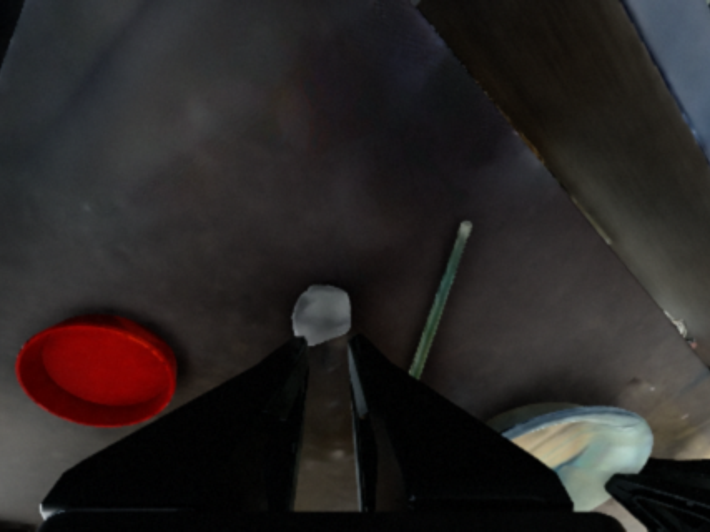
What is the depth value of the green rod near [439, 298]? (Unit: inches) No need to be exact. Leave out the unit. 5
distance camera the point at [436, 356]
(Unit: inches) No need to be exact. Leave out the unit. 6
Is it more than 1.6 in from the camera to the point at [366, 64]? Yes
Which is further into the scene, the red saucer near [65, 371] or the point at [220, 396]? red saucer near [65, 371]
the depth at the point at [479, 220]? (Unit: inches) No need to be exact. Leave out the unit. 5
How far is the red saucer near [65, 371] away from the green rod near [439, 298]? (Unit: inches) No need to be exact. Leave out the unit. 6
